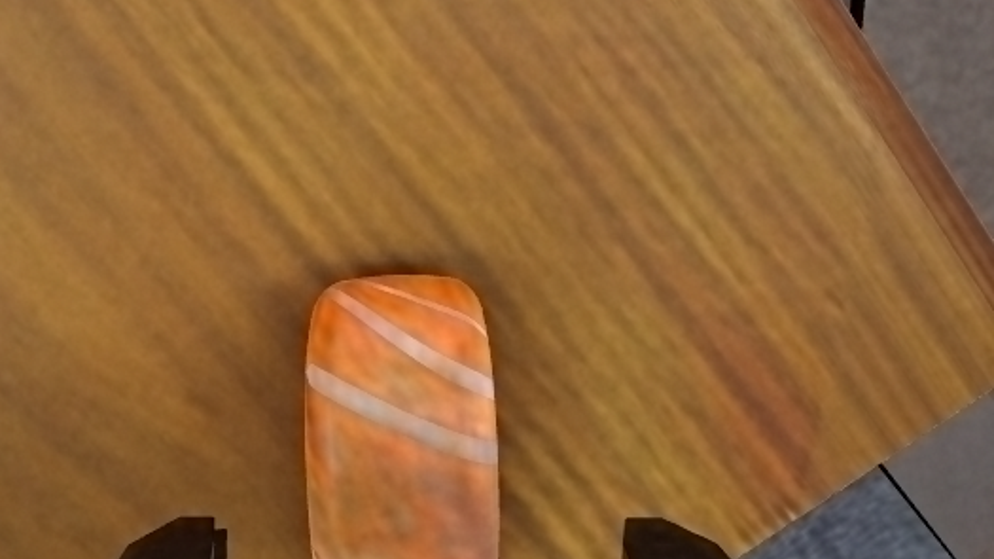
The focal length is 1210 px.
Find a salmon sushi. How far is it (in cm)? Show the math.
Pixel: (415, 472)
Endpoints: (305, 451), (497, 446)
Apparent size = √((497 − 305)² + (451 − 446)²) = 192 px
True size ≈ 2.9 cm
Depth = focal length × true size ÷ apparent size = 1210 × 2.9 ÷ 192 = 18.3 cm
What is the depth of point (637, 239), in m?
0.21
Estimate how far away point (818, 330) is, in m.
0.21
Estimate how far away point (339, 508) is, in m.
0.18
